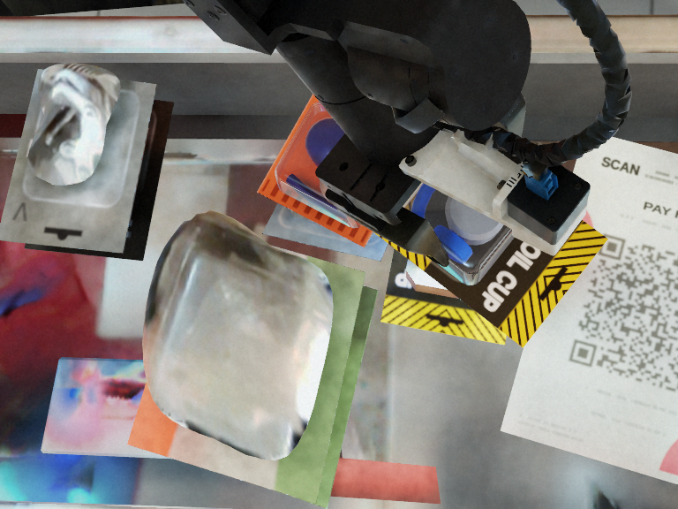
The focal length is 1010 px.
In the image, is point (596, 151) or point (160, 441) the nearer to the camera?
point (160, 441)

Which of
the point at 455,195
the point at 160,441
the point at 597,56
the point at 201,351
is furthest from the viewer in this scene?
the point at 160,441

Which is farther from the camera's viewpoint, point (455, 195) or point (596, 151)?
point (596, 151)

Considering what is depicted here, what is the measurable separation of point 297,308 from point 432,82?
0.742 feet

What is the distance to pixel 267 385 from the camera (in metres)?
0.60

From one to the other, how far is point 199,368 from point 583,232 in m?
0.25

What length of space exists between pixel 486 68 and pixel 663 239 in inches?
12.79

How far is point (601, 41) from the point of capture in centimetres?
35.5

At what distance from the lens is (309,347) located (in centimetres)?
60.1

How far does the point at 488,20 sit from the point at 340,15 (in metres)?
0.06

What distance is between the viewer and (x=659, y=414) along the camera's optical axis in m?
0.67

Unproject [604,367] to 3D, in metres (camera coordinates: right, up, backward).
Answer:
(0.180, -0.076, -0.683)

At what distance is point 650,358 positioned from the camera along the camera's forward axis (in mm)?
682

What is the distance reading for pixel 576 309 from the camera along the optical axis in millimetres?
692

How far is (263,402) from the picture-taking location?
23.41 inches

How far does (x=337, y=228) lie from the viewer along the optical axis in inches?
27.28

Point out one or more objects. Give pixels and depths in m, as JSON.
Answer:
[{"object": "blister pack", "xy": [253, 339], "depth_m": 0.603}, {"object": "grey pack", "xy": [91, 211], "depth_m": 0.681}]

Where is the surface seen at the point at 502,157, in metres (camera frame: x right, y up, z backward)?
(0.079, 0.047, -0.489)
